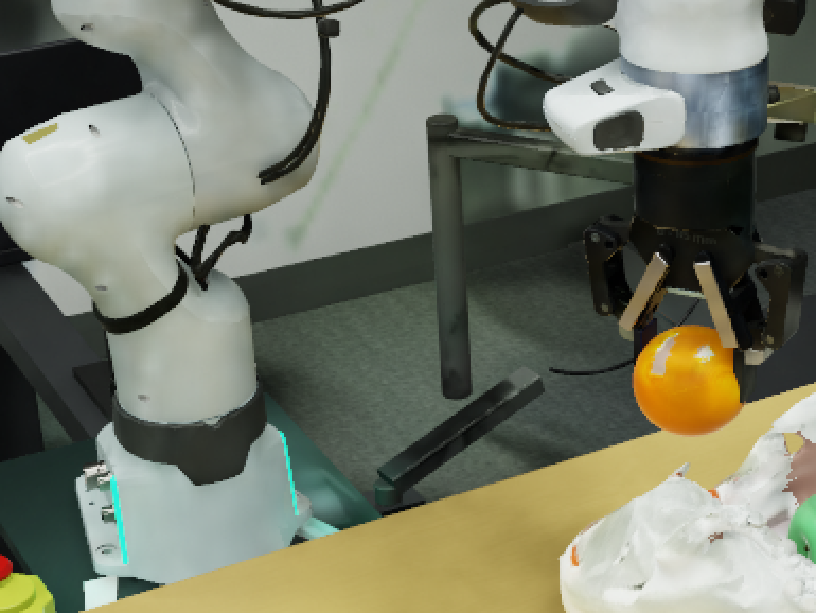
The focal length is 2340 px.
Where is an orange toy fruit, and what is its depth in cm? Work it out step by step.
Pixel: (666, 384)
Edge pixels: (673, 329), (698, 436)
Apparent size = √((698 - 673)² + (436 - 329)²) = 110 px
Real size ≈ 6.9 cm
Distance from the camera = focal length × real size / apparent size = 2340 × 6.9 / 110 = 146.8 cm
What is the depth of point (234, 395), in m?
1.823
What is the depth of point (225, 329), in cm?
179.3
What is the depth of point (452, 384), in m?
2.152
